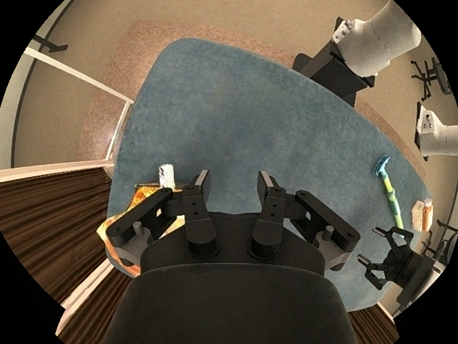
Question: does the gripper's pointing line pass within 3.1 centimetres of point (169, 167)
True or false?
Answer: false

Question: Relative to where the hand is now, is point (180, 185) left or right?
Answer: left

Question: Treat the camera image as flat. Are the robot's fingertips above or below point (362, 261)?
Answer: above

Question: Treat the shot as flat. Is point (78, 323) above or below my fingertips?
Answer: below

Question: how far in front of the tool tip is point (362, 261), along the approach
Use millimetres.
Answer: 20 millimetres

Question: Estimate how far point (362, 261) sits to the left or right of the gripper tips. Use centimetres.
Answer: right 29.5 centimetres

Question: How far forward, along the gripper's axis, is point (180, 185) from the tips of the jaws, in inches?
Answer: 5.1 inches

